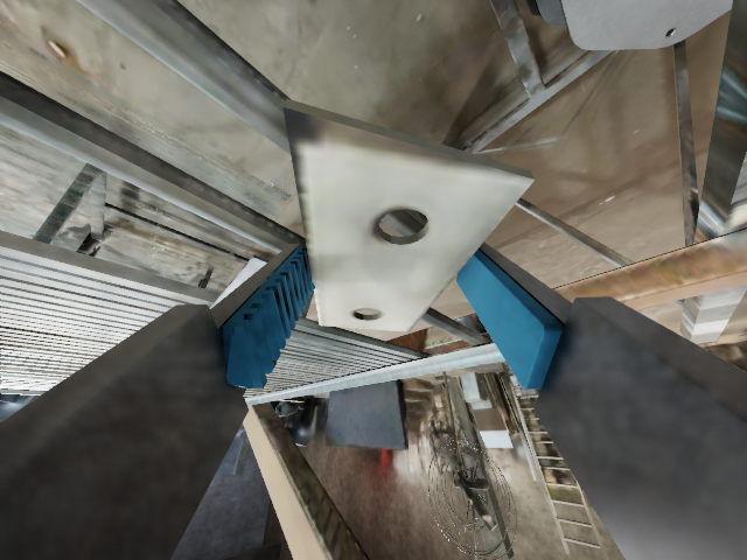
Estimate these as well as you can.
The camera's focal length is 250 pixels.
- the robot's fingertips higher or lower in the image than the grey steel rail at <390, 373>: Higher
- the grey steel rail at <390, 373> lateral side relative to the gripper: Right
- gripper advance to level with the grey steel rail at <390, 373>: 22.4 cm
